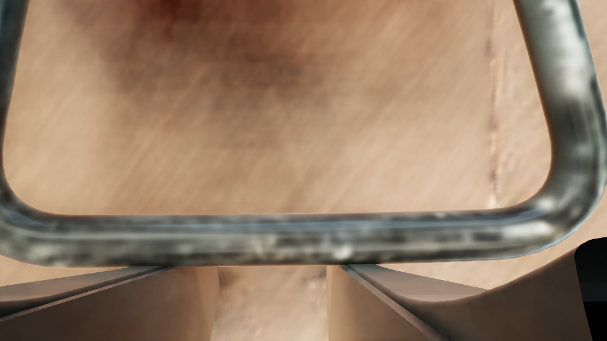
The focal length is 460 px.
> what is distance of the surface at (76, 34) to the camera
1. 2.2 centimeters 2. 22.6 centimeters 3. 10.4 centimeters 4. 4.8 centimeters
3
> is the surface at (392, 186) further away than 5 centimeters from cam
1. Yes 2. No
1
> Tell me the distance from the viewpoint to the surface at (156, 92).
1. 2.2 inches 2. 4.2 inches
2
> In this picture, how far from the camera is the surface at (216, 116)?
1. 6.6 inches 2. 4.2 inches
2
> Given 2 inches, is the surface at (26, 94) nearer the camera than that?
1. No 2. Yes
1
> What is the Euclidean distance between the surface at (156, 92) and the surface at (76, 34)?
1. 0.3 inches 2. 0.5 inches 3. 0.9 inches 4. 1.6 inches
3
